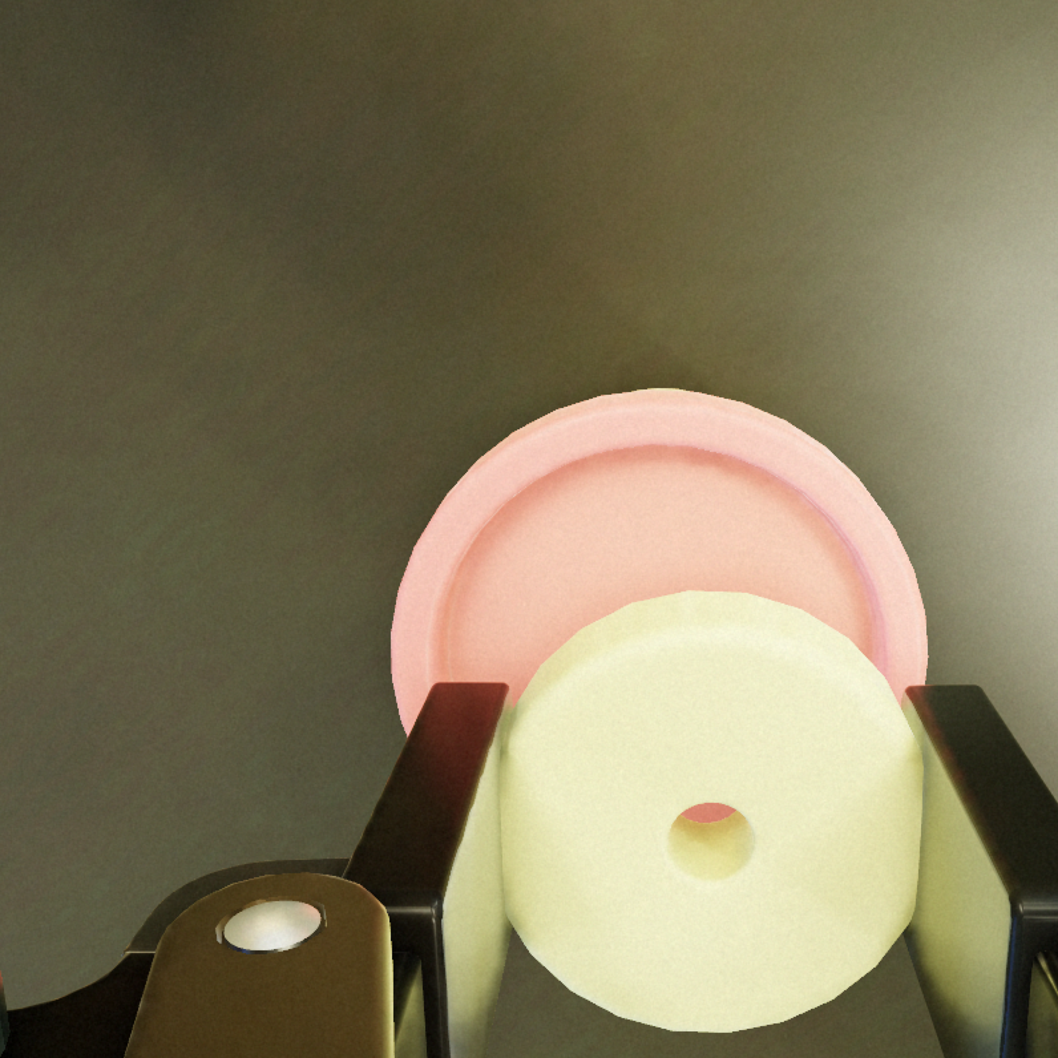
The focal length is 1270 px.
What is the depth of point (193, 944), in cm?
6.5
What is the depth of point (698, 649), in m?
0.098
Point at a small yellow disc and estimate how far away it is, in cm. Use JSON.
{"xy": [624, 694], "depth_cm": 9.9}
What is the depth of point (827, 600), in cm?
13.0
